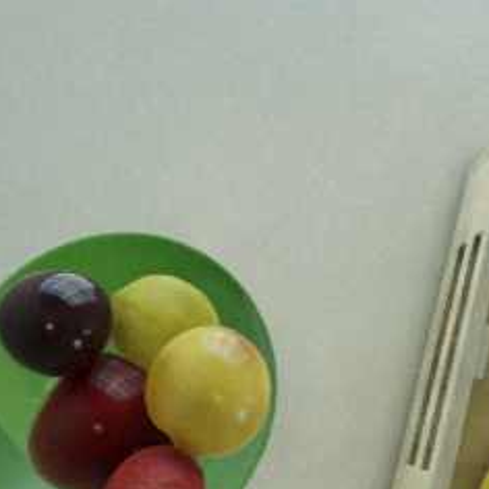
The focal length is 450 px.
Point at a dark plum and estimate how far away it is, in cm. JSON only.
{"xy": [38, 318], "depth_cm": 19.4}
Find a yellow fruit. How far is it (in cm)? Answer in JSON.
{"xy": [210, 396], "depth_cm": 19.0}
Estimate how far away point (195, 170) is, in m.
0.32
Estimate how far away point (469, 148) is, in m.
0.33
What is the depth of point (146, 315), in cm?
22.3
